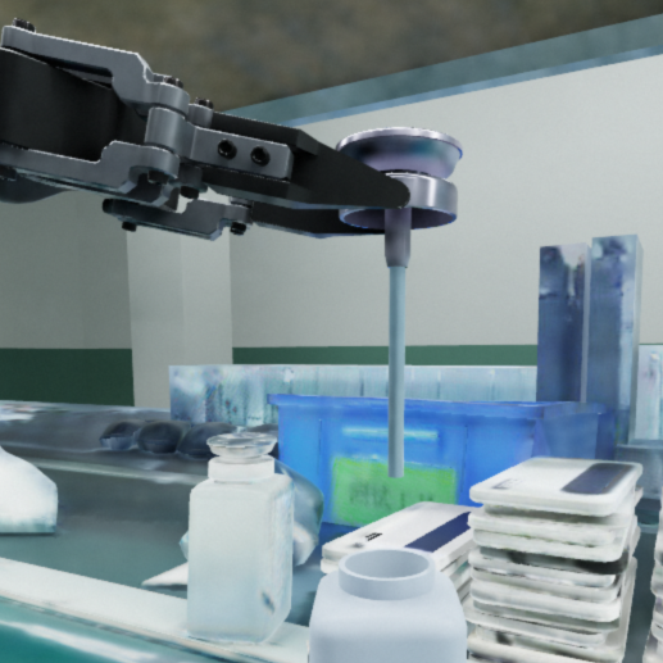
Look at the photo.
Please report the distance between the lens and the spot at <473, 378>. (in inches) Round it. Roughly 54 inches.
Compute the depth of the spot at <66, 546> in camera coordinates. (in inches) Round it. Roughly 23 inches.
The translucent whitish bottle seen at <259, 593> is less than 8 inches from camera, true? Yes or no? No.
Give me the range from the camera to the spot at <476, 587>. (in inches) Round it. Roughly 13 inches.
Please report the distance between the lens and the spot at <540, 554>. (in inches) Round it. Roughly 12 inches.
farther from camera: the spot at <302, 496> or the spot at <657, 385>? The spot at <657, 385>.
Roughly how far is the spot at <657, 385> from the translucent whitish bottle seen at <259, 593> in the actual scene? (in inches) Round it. Roughly 37 inches.
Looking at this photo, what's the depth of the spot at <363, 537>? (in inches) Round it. Roughly 16 inches.
